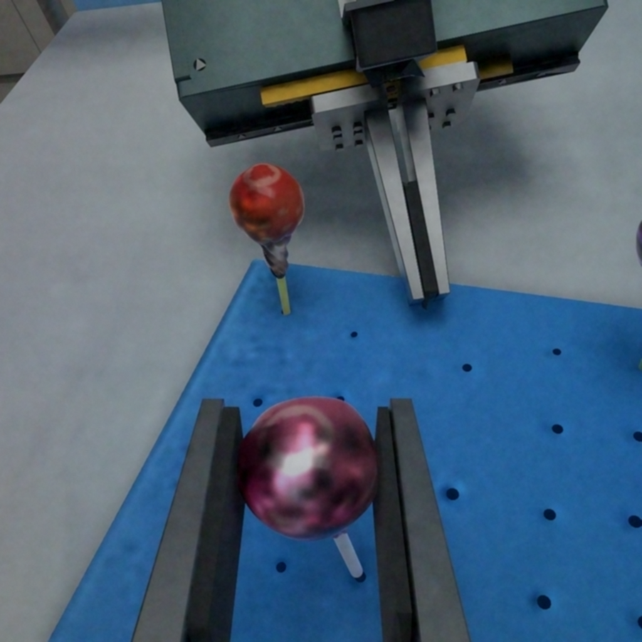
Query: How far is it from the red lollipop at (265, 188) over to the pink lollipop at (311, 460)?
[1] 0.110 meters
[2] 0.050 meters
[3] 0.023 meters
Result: 1
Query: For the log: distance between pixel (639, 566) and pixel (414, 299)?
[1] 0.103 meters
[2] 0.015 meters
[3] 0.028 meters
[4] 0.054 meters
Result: 1
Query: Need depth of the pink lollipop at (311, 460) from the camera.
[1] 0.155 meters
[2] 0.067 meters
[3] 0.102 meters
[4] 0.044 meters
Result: 3
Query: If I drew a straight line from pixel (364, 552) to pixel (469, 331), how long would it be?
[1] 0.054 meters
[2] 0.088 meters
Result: 2
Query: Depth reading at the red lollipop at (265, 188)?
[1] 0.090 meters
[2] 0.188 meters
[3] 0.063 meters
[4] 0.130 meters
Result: 2
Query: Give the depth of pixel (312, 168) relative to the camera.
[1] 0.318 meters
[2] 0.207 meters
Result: 1
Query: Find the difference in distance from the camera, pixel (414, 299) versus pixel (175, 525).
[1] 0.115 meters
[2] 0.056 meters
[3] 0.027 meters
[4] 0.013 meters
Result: 1
